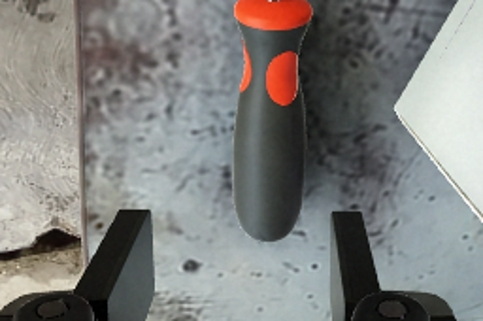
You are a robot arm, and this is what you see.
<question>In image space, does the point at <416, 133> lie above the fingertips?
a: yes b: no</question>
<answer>a</answer>
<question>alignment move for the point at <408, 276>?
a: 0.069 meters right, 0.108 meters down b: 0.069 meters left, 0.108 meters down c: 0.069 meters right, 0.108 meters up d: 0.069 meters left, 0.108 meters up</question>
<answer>a</answer>
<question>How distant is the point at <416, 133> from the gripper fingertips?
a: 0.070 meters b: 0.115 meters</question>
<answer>b</answer>
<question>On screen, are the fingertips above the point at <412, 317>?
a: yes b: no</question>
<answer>a</answer>
